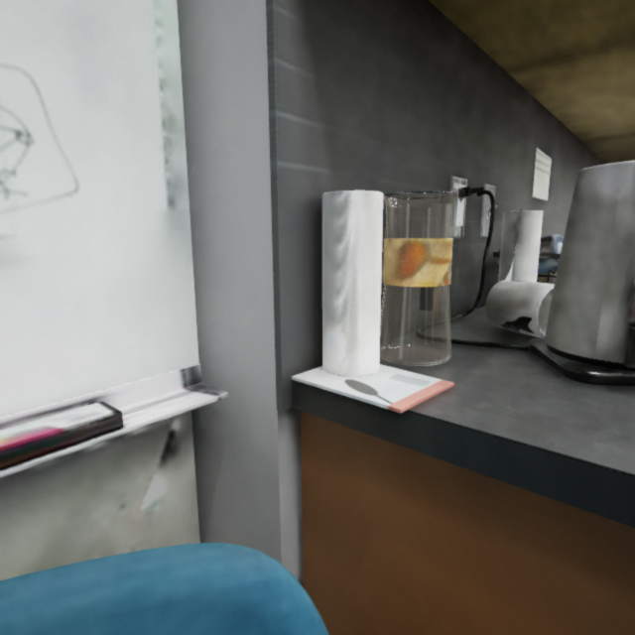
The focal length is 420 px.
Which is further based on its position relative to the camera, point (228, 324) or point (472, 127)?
point (472, 127)

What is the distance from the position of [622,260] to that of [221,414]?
0.512 metres

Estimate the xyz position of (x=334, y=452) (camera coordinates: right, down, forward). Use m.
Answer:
(0.020, 0.157, 0.490)

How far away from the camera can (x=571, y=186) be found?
60.57 inches

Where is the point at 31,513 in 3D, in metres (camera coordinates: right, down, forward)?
(-0.311, 0.213, 0.458)

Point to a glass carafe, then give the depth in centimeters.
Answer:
(419, 263), 50.6 centimeters

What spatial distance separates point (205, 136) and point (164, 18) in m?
0.133

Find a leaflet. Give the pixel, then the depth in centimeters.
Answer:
(402, 386), 44.7 centimeters

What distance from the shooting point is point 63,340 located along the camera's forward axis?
0.444 metres

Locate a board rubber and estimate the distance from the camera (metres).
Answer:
[13, 446], 0.369 metres

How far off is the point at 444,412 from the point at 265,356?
0.214 meters

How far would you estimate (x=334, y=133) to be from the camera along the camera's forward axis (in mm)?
506

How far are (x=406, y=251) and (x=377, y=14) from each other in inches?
12.31

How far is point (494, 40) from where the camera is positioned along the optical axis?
76.3cm

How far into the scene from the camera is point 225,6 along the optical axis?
45.7 cm

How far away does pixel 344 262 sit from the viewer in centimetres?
45.6

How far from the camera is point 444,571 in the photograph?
0.418 m

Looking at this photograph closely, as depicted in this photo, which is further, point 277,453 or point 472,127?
point 472,127

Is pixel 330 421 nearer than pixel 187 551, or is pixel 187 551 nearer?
pixel 187 551

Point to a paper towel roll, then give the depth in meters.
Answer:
[348,352], 0.473 meters

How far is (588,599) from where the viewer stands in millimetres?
334
